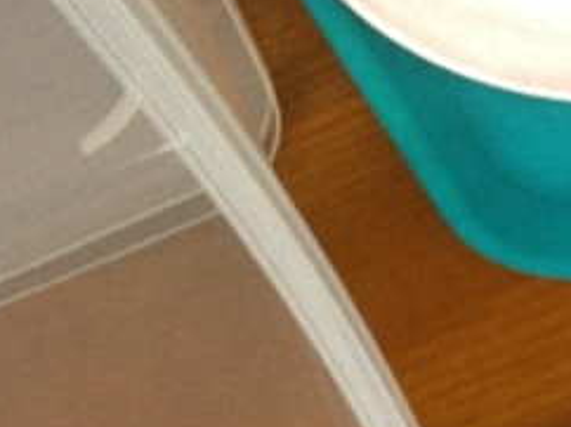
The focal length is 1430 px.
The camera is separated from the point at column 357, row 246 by 34 cm.
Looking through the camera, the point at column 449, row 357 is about 38 cm away.
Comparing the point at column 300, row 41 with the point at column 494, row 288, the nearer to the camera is the point at column 300, row 41.
